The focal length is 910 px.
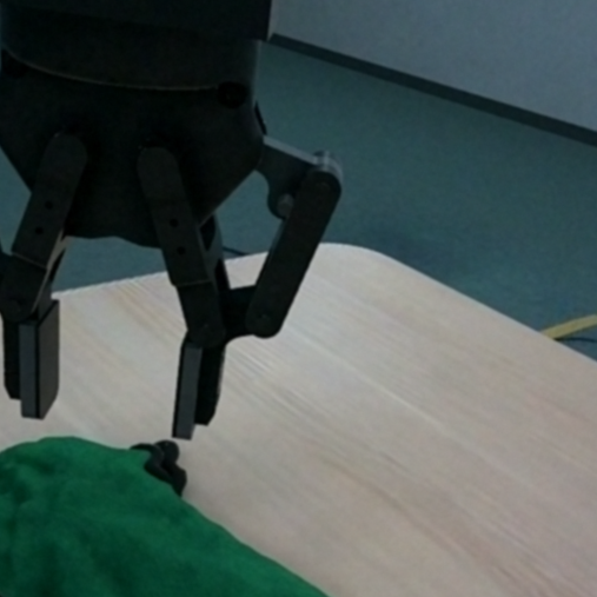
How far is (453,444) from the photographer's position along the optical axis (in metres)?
0.516

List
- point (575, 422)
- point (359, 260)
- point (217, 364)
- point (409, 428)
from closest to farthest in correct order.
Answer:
point (217, 364), point (409, 428), point (575, 422), point (359, 260)

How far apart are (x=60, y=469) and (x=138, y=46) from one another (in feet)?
0.771

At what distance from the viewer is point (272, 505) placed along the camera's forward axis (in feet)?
1.446

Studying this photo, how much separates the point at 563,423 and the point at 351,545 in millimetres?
196

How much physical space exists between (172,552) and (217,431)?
0.140 meters

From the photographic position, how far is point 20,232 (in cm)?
27.7

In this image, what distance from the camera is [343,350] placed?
0.602m

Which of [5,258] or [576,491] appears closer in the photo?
[5,258]

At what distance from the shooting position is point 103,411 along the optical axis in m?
0.494

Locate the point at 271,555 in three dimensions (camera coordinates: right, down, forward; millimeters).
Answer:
(-12, 115, 408)

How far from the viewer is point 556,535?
45.2 centimetres

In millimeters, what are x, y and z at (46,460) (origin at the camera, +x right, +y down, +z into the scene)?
(-114, 73, 412)

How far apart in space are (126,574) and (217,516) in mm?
85

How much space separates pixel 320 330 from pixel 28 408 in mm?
334

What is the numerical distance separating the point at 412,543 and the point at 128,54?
28.3 centimetres

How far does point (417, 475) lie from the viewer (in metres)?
0.482

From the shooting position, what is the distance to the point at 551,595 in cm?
41.1

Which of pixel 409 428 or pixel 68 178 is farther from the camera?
pixel 409 428

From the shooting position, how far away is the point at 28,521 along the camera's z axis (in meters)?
0.362

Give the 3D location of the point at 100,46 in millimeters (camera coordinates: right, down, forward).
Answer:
(-51, -64, 233)

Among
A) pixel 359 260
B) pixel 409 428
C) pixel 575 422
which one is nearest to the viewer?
pixel 409 428

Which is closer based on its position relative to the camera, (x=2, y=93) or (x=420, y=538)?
(x=2, y=93)
